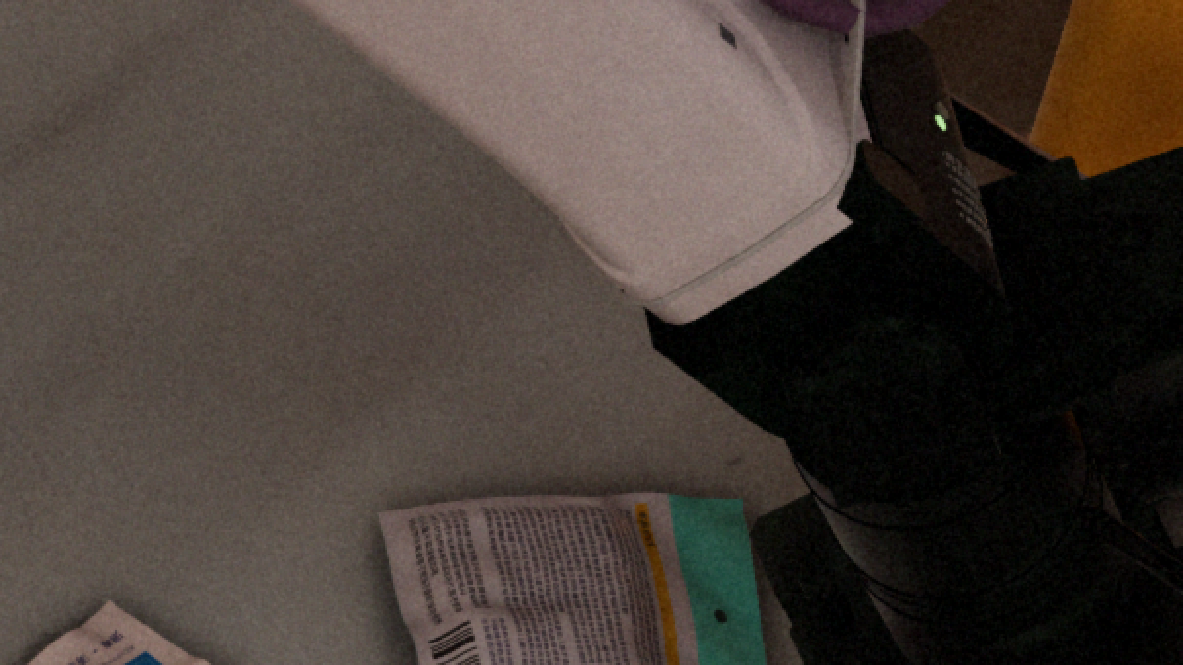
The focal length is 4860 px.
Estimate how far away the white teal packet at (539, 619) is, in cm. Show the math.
Real size ≈ 9.5 cm
Edges: (403, 619), (760, 619)
Size in pixels = 760 - 403 = 357 px
Depth = focal length * real size / size in pixels = 4860 * 9.5 / 357 = 129.3 cm
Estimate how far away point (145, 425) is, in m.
1.28
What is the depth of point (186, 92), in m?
1.36
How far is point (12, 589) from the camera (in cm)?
124.8
